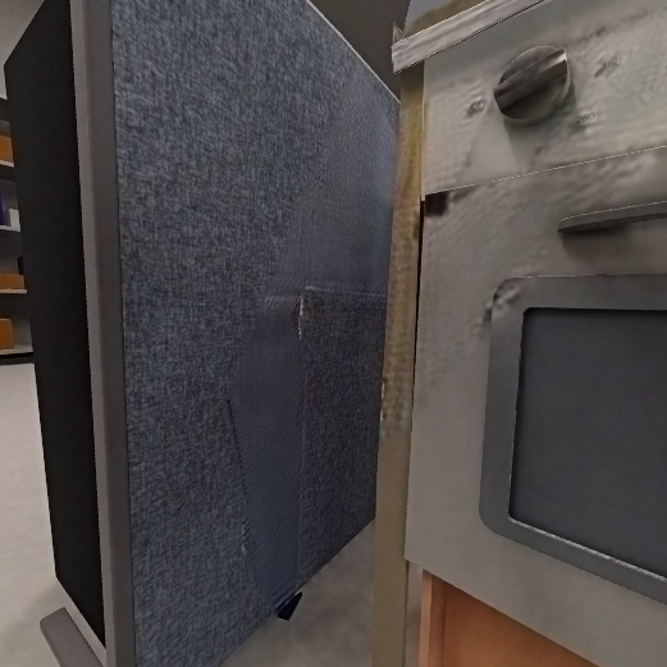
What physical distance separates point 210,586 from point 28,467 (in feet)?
3.060

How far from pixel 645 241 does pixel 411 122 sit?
18.5cm

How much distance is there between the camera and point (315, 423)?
0.536 meters

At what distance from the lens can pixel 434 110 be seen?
0.860ft

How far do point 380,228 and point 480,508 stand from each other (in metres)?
0.478

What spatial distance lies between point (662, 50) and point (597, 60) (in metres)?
0.030

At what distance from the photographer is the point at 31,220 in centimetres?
51.8

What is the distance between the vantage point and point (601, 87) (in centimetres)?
19.9

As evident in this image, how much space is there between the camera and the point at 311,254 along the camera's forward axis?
48.0cm

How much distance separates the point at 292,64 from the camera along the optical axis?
1.357ft

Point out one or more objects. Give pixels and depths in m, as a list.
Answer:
- gray stove knob (540, 74): 0.200 m

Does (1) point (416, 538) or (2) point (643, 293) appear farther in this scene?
(1) point (416, 538)

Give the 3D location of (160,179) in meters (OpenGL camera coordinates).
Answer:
(-0.150, 0.134, -0.318)

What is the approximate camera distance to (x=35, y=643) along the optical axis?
493mm

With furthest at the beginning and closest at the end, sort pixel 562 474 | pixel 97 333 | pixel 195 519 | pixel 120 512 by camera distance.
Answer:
pixel 195 519 > pixel 120 512 > pixel 97 333 > pixel 562 474

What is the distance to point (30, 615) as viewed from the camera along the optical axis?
53.9cm

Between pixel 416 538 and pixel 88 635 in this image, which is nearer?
pixel 416 538

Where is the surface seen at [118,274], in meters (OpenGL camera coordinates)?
(-0.177, 0.048, -0.300)
